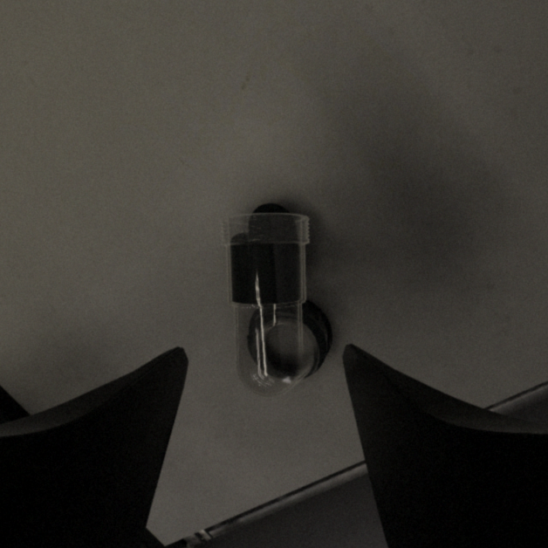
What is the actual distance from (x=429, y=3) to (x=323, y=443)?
33.0 centimetres

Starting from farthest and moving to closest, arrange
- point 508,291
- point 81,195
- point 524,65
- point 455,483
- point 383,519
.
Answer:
point 81,195
point 508,291
point 524,65
point 383,519
point 455,483

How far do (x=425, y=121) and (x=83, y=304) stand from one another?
0.316 meters

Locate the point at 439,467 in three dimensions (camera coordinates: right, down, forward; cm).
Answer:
(3.7, 4.3, 6.5)

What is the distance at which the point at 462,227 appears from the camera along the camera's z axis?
194 mm

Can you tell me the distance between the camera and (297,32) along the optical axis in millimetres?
180

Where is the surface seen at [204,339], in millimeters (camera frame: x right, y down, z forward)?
(-62, 58, 261)

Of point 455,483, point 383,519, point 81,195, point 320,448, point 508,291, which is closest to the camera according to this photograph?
point 455,483

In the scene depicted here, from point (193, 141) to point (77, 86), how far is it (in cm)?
9.8

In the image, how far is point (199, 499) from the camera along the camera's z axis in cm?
32.6

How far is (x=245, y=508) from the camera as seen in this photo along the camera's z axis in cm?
31.5

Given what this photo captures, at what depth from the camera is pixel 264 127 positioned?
0.200 metres

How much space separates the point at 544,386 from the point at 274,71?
307mm

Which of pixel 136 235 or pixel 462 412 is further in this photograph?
pixel 136 235

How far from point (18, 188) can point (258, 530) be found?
1.489ft

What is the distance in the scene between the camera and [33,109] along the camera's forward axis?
0.229 m

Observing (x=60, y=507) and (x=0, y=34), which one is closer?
(x=60, y=507)

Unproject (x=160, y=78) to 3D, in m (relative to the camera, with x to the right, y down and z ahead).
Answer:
(-0.079, -0.137, 0.204)

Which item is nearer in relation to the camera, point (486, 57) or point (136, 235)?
point (486, 57)

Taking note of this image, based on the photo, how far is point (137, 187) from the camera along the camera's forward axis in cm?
23.1

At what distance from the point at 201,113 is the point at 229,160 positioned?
0.037 meters

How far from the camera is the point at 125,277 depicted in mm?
259

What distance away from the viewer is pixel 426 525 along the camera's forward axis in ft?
0.238
